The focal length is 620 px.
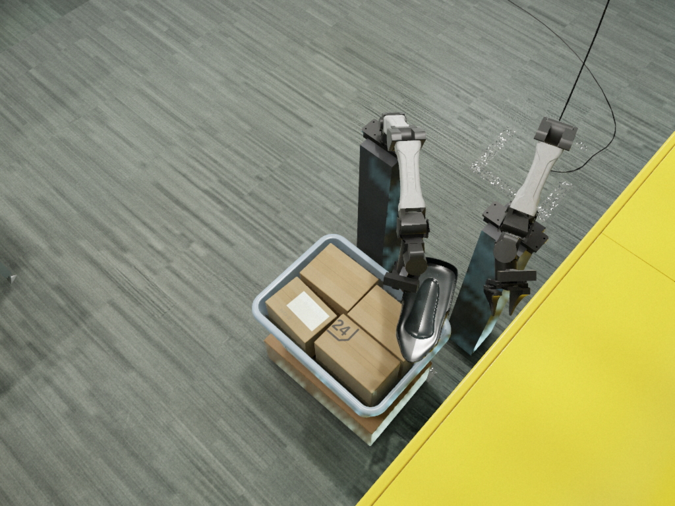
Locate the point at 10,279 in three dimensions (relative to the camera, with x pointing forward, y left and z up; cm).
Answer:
(274.8, 145.8, -11.9)

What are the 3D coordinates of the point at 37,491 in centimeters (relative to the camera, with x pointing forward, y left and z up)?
(231.0, 112.2, -89.5)

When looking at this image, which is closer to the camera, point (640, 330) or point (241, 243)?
point (640, 330)

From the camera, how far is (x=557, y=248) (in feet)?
9.236

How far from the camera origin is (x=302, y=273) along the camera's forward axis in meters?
2.158

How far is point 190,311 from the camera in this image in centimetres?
267.4

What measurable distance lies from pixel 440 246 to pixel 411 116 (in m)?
0.794

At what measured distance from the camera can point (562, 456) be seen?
0.927m

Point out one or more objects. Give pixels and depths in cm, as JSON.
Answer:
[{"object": "cardboard box", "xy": [345, 337], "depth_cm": 203.9}, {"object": "black housing", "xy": [441, 277], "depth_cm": 183.4}]

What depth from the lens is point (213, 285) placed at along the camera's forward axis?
2.737 metres

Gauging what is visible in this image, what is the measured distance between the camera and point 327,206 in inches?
115.87

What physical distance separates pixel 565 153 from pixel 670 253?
6.975ft

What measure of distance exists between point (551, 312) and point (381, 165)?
1.107 meters

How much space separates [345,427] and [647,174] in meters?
1.594

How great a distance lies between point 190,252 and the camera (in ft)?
9.263

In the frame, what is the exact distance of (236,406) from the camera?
246.4 centimetres

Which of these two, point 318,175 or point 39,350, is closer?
point 39,350

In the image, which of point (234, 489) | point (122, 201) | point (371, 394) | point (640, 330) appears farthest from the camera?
point (122, 201)
